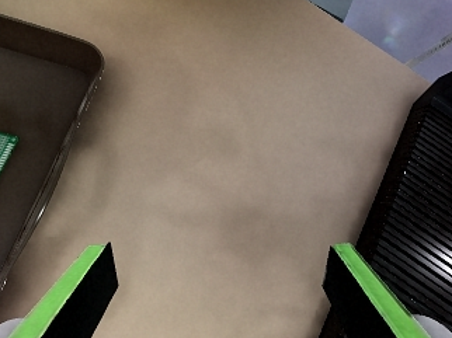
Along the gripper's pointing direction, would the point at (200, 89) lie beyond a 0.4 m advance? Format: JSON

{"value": false}

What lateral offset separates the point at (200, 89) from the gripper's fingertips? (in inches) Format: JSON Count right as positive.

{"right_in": -0.9}

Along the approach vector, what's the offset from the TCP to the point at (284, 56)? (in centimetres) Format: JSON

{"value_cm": 21.1}

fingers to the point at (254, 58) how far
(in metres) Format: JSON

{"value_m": 0.232}

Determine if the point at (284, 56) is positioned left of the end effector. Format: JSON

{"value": false}

